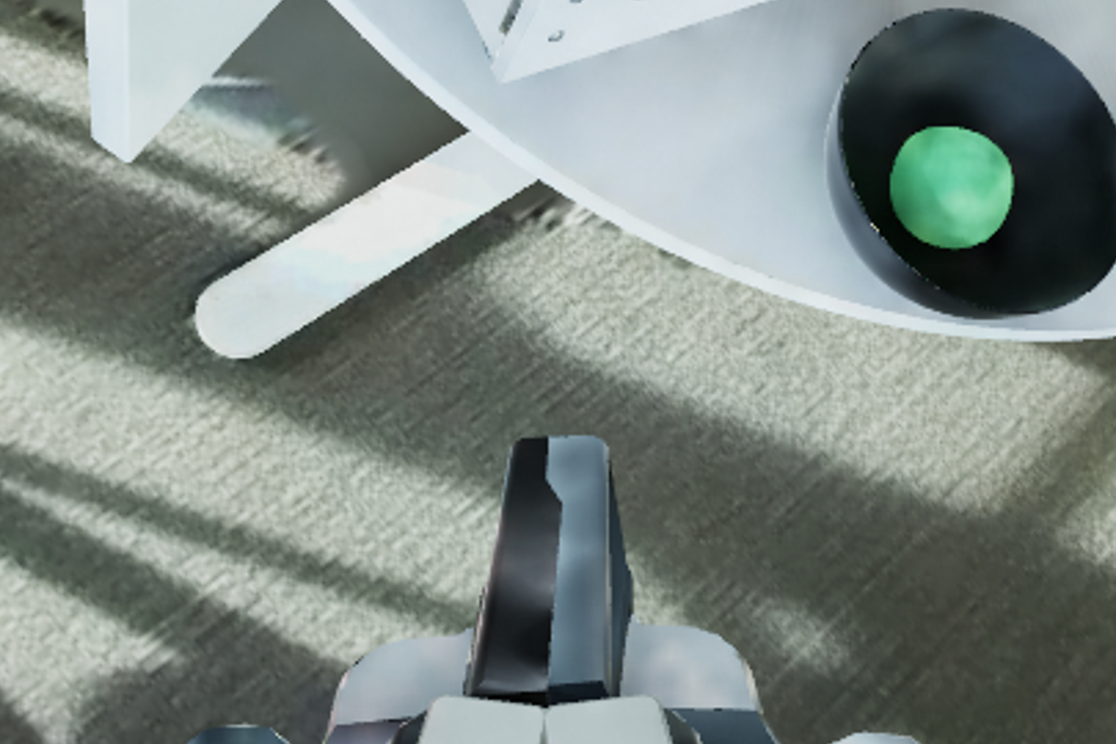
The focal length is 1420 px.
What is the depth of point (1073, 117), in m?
0.765
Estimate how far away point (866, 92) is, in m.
0.762
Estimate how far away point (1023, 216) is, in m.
0.782
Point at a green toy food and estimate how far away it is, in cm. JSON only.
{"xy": [971, 202], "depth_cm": 71.0}
